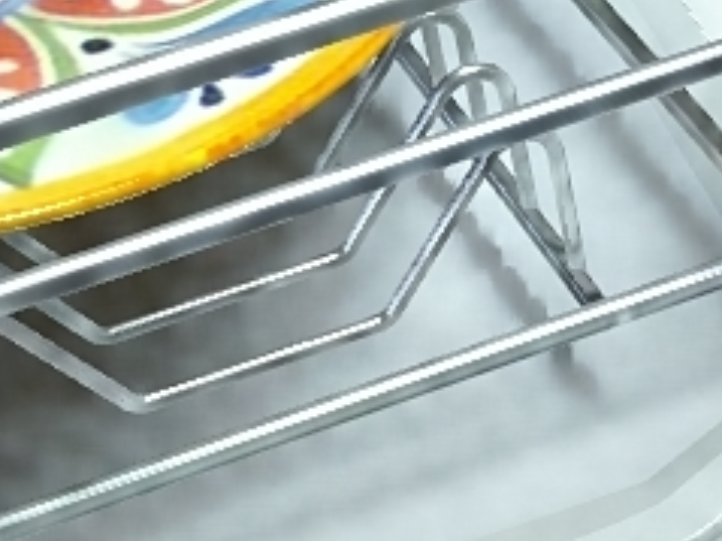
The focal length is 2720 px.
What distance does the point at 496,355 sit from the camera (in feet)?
1.780

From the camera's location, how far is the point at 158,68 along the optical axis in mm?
454

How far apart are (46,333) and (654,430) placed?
5.44 inches

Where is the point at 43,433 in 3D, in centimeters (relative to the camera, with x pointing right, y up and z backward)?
(-6.7, -3.4, -57.6)

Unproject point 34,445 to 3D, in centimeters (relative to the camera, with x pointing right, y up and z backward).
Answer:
(-6.9, -3.7, -57.4)

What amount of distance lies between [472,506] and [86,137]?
106mm

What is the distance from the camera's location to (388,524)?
54.4 centimetres

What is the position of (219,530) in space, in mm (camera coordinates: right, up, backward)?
(-29, -52, -548)

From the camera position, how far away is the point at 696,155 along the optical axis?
623 mm

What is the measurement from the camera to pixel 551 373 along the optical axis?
57.3cm

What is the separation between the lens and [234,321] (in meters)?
0.598

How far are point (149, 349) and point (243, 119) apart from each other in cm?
8.4

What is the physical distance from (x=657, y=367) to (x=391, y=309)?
0.199 ft

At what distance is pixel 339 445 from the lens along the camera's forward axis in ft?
1.848

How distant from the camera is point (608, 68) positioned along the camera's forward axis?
0.655 metres

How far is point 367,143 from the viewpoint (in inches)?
25.29
